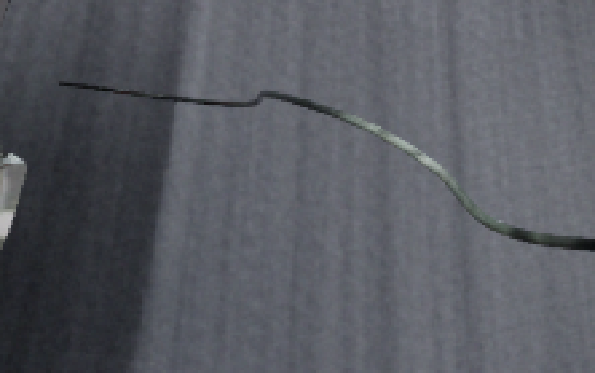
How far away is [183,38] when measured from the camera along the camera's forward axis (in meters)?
1.794

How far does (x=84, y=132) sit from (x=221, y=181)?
208mm

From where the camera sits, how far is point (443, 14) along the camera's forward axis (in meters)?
1.928

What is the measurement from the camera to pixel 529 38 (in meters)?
1.933

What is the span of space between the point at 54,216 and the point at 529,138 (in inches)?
28.43

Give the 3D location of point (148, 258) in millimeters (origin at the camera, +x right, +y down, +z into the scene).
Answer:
(-198, 97, 1566)

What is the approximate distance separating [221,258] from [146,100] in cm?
28.1

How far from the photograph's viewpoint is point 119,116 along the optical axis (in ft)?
5.535

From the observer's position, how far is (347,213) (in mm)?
1672

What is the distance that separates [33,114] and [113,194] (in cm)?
17.7

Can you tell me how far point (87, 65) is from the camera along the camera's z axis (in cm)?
172.8

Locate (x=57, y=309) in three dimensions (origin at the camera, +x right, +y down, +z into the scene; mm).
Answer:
(-307, 159, 1497)

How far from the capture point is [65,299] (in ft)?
4.946

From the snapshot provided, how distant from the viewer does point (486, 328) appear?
5.289 feet

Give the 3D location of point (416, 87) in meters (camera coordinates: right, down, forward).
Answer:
(0.181, -0.152, 1.829)

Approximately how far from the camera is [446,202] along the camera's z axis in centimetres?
171.6
